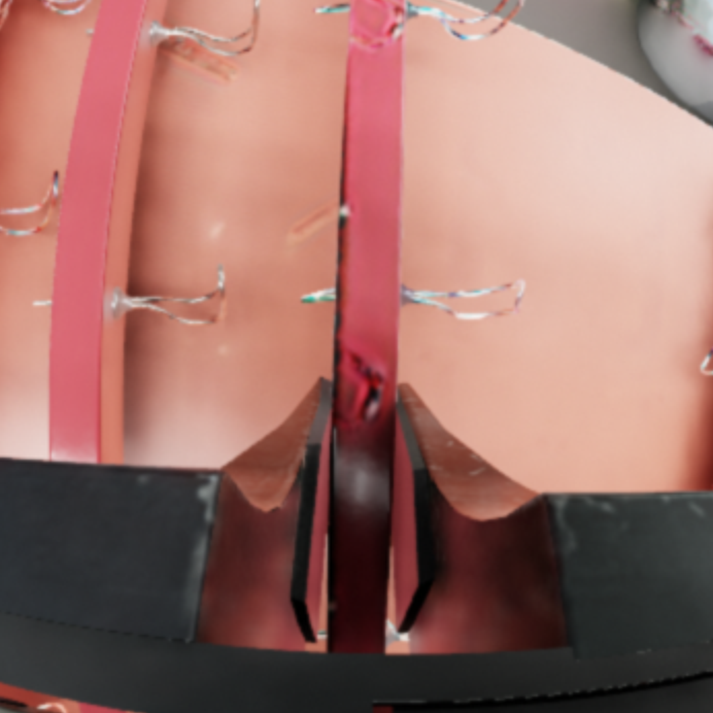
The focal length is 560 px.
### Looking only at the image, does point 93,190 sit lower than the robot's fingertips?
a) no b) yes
a

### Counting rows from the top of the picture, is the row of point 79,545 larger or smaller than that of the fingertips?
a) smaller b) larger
b

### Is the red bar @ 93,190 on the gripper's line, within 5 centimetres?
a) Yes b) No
b

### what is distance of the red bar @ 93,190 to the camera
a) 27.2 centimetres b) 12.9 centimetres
b

